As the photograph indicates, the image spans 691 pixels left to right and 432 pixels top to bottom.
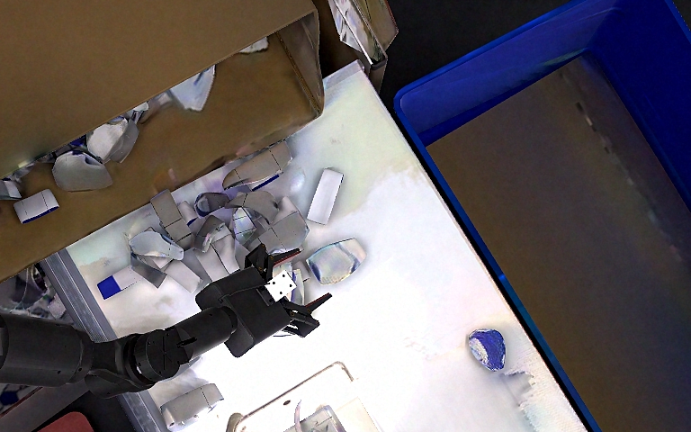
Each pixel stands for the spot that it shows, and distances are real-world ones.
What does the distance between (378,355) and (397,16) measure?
108.1cm

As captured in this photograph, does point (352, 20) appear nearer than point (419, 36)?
Yes

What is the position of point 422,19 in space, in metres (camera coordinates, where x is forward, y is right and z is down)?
(2.511, 0.176, -0.449)

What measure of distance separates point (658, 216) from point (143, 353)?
3.714 feet

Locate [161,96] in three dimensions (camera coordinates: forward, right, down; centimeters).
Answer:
(168.5, -28.2, -18.3)

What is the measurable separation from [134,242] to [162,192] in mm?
87

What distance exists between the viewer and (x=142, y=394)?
164.3 centimetres

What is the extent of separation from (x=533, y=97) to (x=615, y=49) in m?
0.171

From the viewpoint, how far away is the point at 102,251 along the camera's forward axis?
1.672 m

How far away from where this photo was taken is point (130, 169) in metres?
1.666

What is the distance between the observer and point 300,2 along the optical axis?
4.249 ft

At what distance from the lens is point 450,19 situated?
2513 millimetres

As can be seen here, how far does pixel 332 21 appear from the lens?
1.873m

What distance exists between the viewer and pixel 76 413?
2324 mm

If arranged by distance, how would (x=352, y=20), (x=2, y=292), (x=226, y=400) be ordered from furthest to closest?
(x=2, y=292) → (x=352, y=20) → (x=226, y=400)

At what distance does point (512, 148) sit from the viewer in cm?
203.2

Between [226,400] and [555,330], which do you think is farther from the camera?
[555,330]
